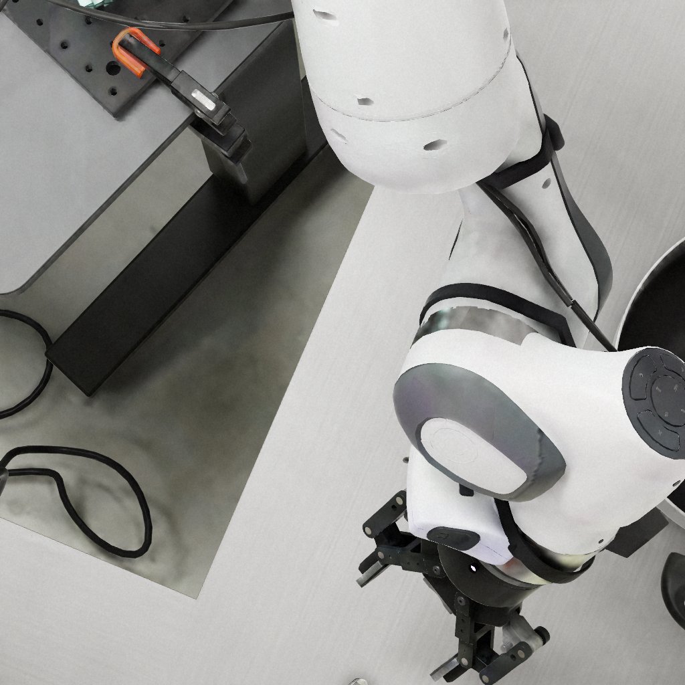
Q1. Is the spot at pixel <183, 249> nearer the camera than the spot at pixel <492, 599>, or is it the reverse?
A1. The spot at pixel <492, 599>.

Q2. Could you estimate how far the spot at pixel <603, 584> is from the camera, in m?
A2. 1.94 meters.

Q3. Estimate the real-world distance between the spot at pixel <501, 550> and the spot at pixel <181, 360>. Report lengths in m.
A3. 1.29 meters.

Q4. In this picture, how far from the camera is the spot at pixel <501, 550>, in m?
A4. 1.64 meters.

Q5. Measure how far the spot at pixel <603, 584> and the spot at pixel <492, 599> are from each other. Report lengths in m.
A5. 0.26 meters.

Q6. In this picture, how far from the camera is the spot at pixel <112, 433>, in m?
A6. 2.89 meters.

